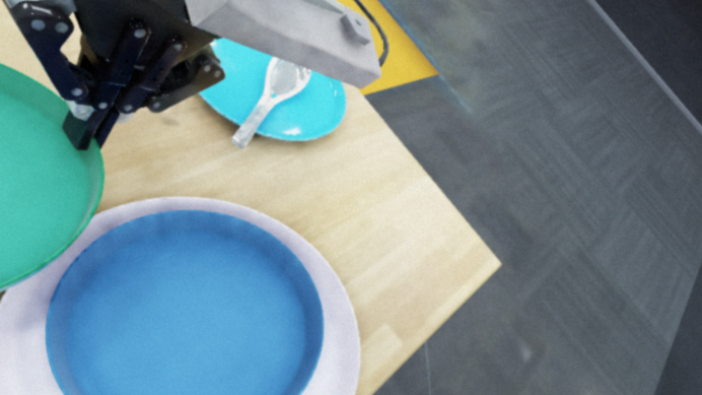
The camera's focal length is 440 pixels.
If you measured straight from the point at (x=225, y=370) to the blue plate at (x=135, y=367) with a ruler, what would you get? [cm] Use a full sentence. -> The point at (x=225, y=370) and the blue plate at (x=135, y=367) sit about 6.0 centimetres from each other.
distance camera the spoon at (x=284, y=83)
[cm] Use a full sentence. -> The spoon at (x=284, y=83) lies at roughly 52.5 centimetres from the camera.
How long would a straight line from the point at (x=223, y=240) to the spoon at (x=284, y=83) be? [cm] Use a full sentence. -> The distance separating the point at (x=223, y=240) and the spoon at (x=284, y=83) is roughly 21.2 centimetres.
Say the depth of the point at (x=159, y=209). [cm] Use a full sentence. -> The distance from the camera to the point at (x=159, y=209) is 37.9 centimetres.
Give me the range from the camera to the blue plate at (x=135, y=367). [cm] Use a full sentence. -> The blue plate at (x=135, y=367) sits 31.2 centimetres from the camera.
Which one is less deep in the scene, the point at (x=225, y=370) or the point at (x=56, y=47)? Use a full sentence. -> Between the point at (x=225, y=370) and the point at (x=56, y=47), the lens is nearest to the point at (x=56, y=47).
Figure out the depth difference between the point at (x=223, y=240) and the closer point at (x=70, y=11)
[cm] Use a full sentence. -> The extra depth of the point at (x=223, y=240) over the point at (x=70, y=11) is 13.3 centimetres.
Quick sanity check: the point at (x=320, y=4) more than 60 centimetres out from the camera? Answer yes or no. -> no
